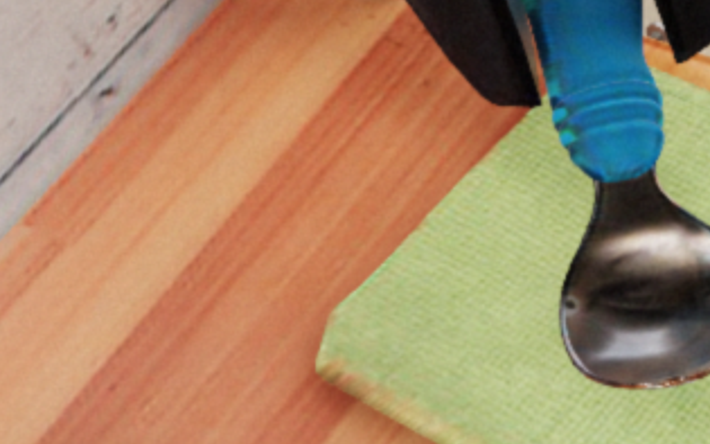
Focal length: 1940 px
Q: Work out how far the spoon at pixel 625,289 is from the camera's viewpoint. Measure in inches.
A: 12.3
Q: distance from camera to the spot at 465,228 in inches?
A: 17.3
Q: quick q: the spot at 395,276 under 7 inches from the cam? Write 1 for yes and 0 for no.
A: 0
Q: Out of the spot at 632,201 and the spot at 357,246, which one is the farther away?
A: spot at 357,246
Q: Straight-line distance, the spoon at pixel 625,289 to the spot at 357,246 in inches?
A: 5.8
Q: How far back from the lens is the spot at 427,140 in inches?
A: 18.5
